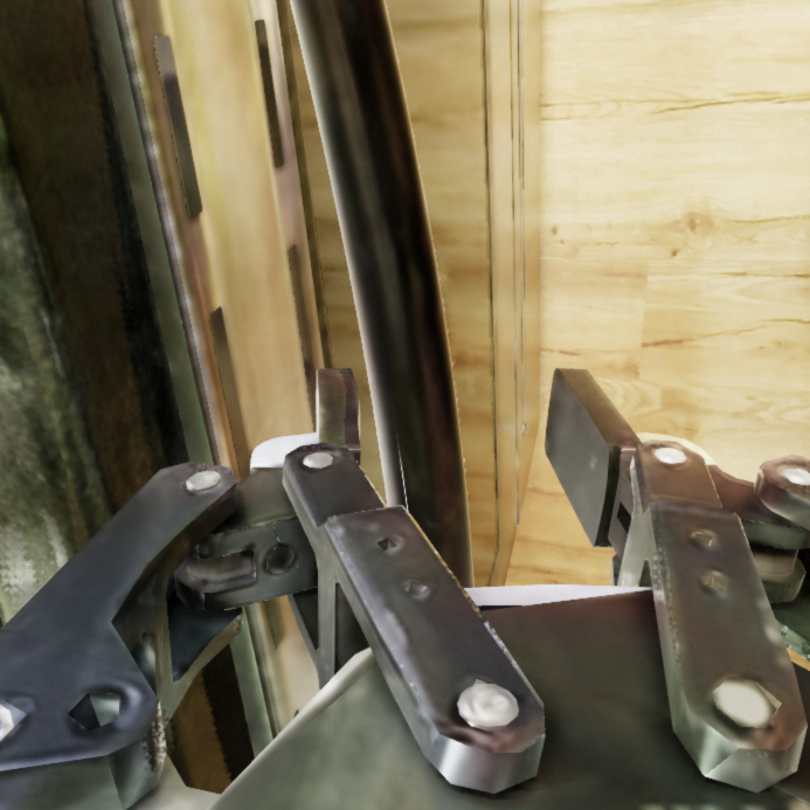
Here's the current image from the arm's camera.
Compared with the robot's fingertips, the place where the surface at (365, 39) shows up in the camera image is higher.
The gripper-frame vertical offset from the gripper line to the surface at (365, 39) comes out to 0.076 metres up.
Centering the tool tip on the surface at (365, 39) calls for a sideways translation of 0.015 metres to the left.
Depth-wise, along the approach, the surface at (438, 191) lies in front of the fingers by 0.309 metres.
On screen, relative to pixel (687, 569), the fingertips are higher.
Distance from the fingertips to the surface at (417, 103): 0.278 metres.
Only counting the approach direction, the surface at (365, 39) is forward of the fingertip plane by 0.050 metres.
